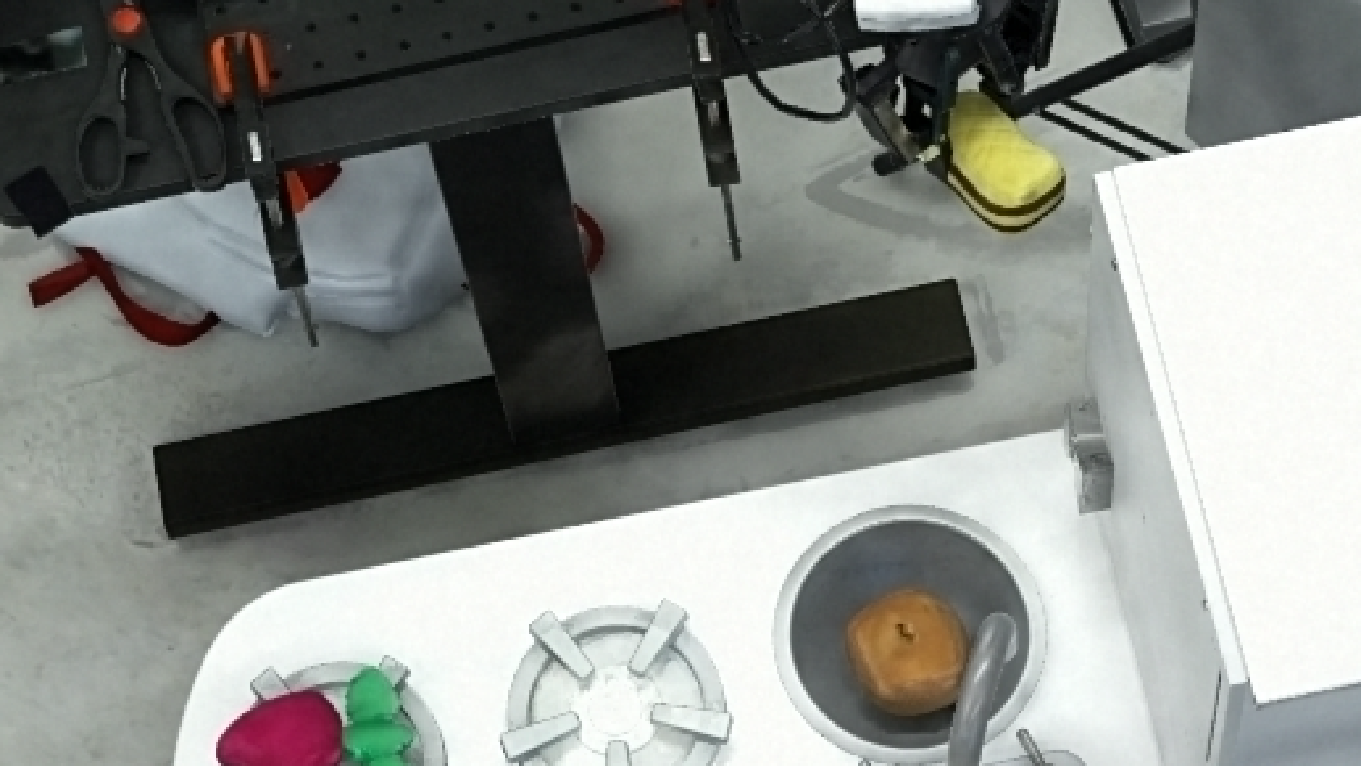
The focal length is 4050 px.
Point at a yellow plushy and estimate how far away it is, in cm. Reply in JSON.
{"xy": [988, 151], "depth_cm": 225.3}
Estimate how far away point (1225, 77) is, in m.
2.541
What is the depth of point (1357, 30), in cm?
232.5
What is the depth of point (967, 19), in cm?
209.6
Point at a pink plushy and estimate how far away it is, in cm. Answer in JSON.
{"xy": [296, 733], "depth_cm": 237.0}
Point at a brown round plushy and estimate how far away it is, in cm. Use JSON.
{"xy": [888, 656], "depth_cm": 244.0}
